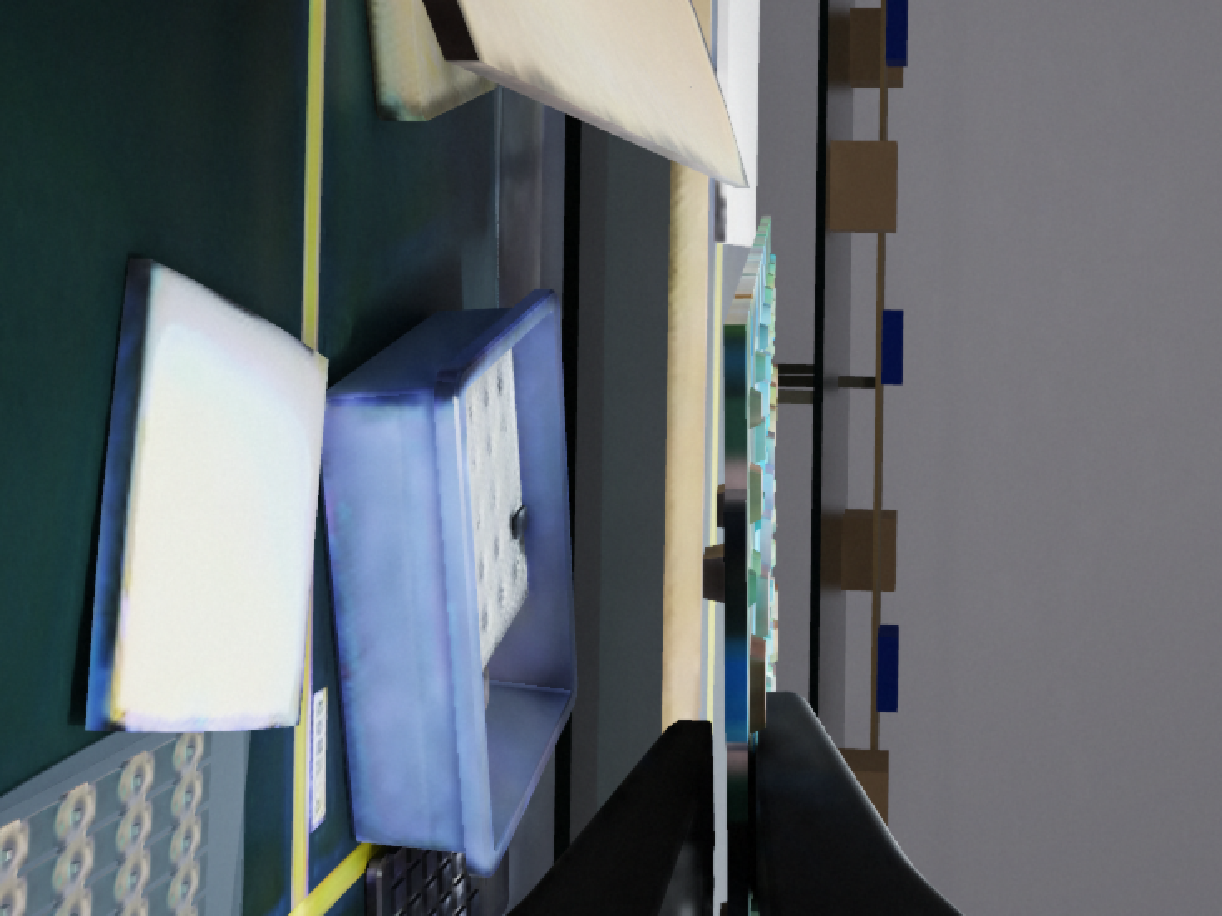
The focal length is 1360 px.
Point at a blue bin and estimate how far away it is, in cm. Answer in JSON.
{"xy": [449, 772], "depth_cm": 65.8}
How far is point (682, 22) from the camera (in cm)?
26.0
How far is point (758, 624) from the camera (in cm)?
10.4
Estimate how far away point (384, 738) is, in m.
0.66
